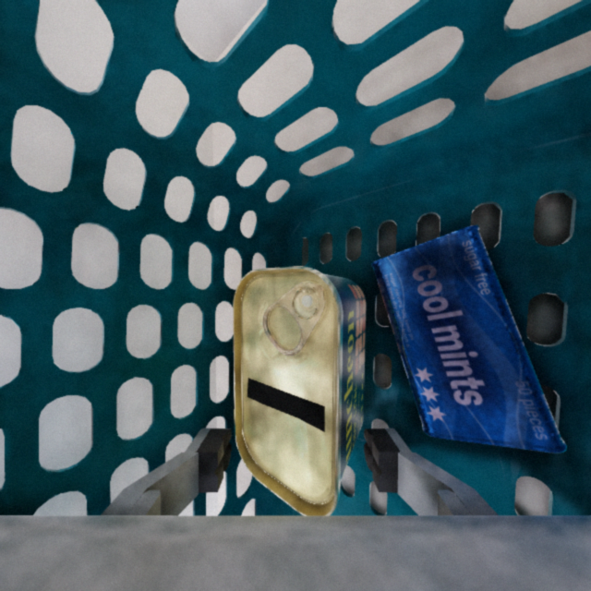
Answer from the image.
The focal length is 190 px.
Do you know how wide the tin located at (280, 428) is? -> 67 mm.
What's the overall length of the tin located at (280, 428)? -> 102 mm.
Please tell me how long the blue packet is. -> 79 mm.
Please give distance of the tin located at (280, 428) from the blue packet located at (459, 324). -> 85 mm.
